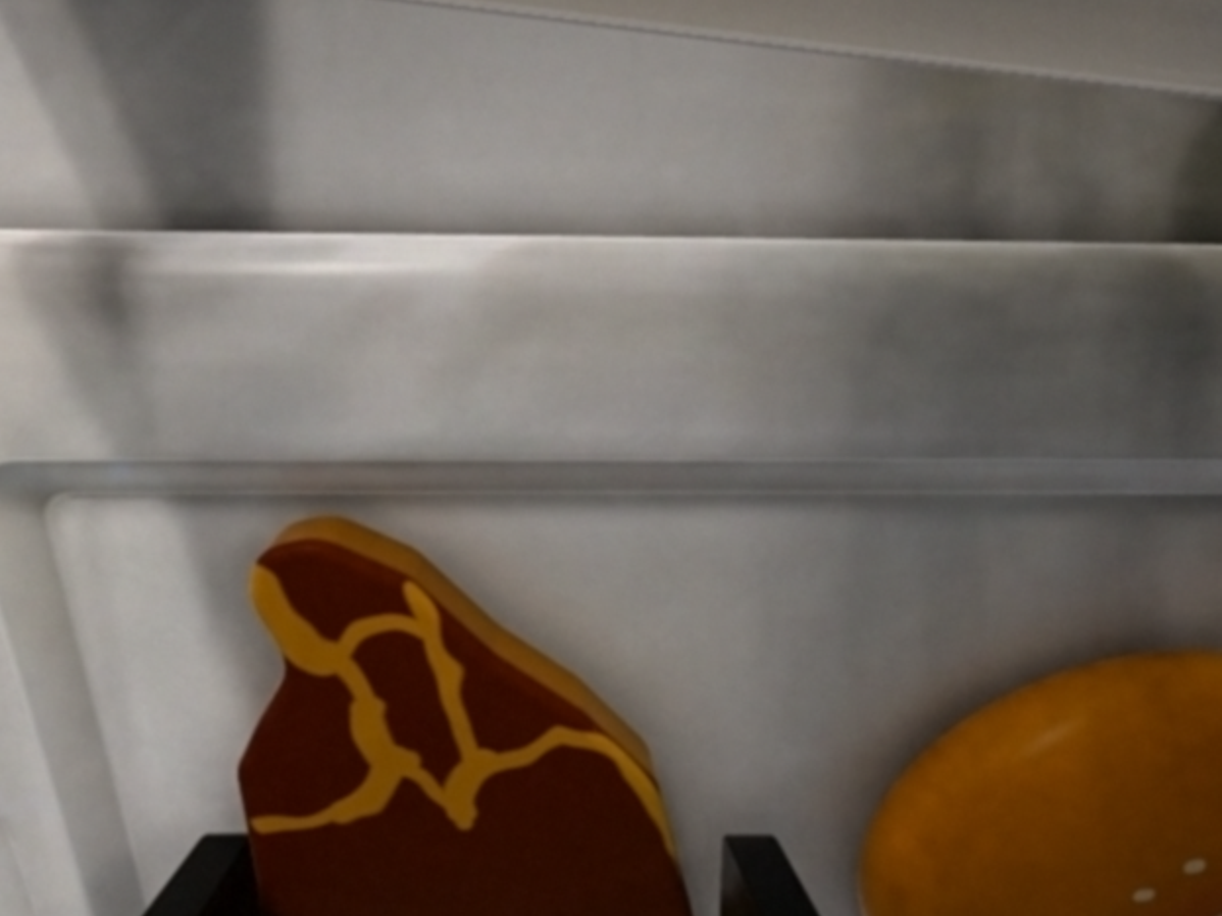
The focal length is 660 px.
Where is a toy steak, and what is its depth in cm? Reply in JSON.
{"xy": [520, 818], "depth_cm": 8.1}
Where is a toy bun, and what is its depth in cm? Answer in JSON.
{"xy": [1011, 879], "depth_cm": 8.0}
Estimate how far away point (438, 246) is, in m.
0.065
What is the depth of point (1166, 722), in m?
0.076
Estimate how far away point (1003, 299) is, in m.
0.066
